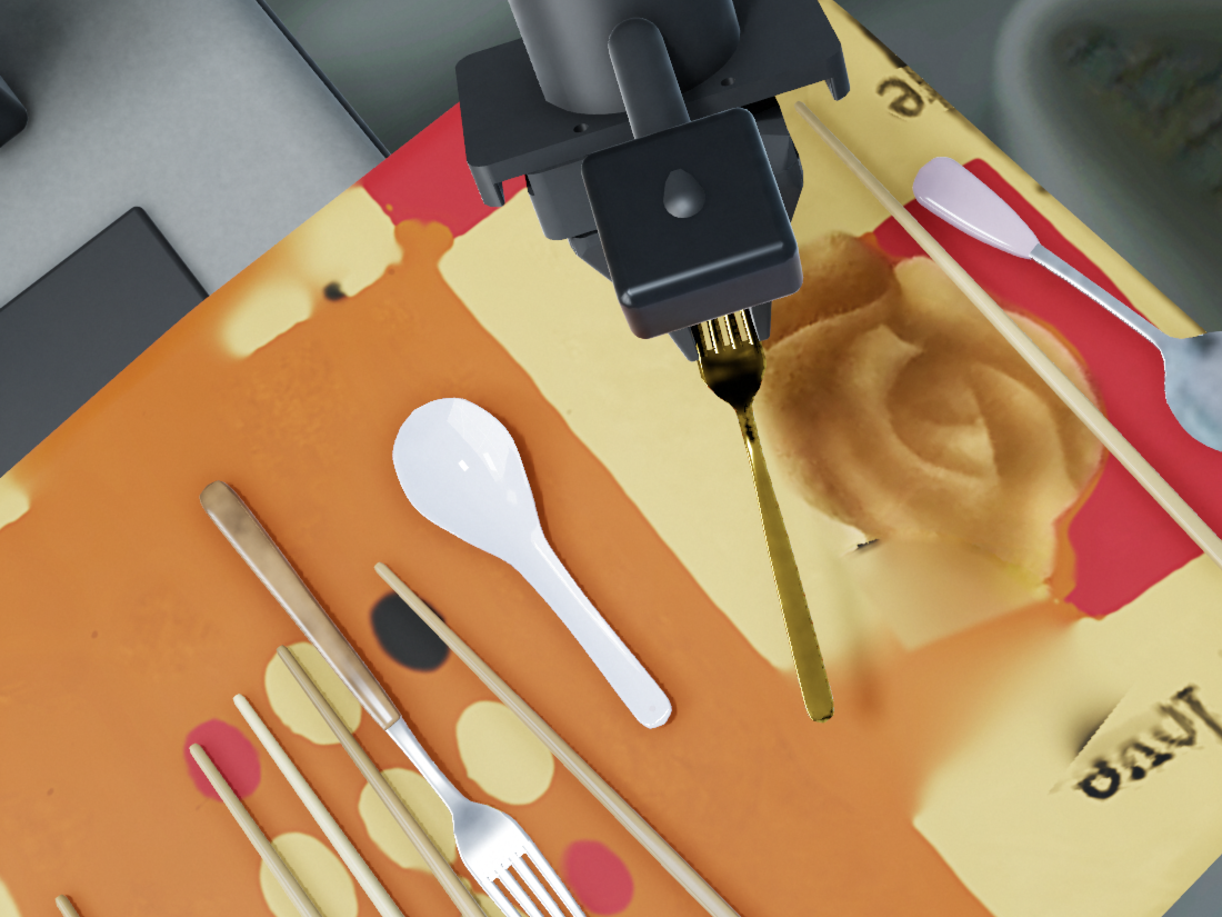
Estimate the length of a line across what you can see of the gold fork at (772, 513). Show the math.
Physical size: about 11.9 cm
Edges: (727, 345), (829, 719)
Apparent size = sqrt((829 - 727)^2 + (719 - 345)^2) = 388 px
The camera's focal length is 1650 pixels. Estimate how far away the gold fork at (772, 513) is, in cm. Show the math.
Distance from the camera = focal length * physical size / apparent size = 1650 * 11.9 / 388 = 50.6 cm
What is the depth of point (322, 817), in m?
0.57
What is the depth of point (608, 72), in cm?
42.2
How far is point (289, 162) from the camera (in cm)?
103.3
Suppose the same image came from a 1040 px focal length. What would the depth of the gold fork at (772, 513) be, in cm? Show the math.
Distance from the camera = focal length * physical size / apparent size = 1040 * 11.9 / 388 = 31.9 cm
